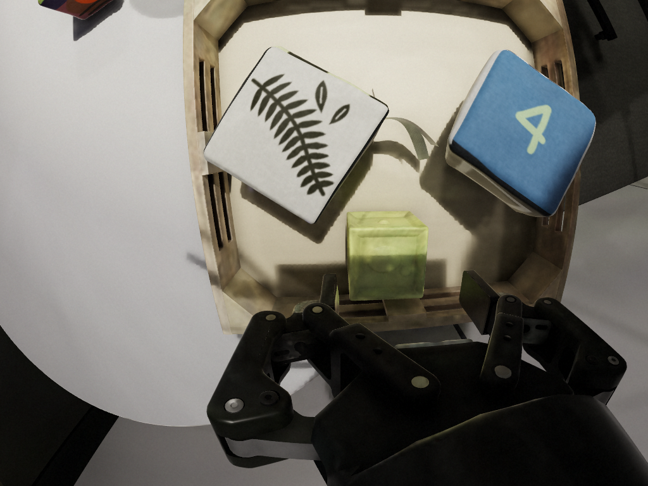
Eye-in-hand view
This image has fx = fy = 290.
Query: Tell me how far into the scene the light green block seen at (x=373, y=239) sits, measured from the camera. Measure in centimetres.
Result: Close to 19.3 centimetres.
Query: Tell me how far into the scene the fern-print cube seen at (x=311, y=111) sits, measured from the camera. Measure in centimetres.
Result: Close to 14.2 centimetres.
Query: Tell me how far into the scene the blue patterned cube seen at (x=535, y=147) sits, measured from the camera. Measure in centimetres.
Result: Close to 13.1 centimetres.
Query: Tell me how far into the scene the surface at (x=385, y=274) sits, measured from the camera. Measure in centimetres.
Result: Close to 20.1 centimetres.
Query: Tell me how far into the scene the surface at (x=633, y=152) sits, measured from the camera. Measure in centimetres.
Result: Close to 82.7 centimetres.
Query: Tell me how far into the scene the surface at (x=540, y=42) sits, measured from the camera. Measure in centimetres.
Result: Close to 16.7 centimetres.
